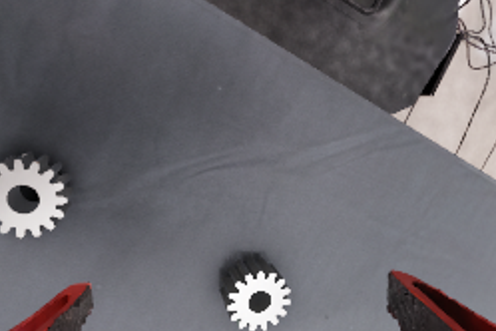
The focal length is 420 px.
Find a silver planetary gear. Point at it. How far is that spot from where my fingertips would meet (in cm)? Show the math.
Where the fingertips would meet: at (241, 279), depth: about 14.1 cm
Silver planetary gear: at (242, 290), depth: about 25.9 cm
Ahead = object depth - fingertip depth = 25.9 - 14.1 = 11.8 cm
Right of the fingertips: about -0.2 cm
Down from the fingertips: about 3.0 cm
Straight-line distance = sqrt(ahead^2 + right^2 + down^2) = sqrt(11.8^2 + (-0.2)^2 + 3.0^2) = 12.2 cm
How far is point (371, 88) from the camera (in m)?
0.91
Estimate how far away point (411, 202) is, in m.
0.31
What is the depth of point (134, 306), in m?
0.27
